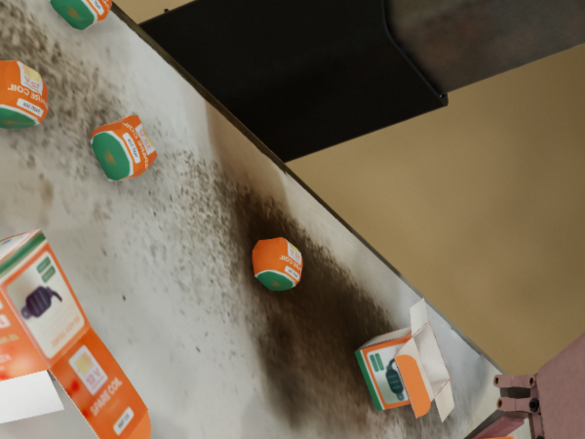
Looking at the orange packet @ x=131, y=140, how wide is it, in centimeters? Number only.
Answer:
3.1
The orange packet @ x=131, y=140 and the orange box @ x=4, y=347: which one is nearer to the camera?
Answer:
orange box
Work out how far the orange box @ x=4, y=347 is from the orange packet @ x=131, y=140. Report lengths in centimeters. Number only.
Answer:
19.1
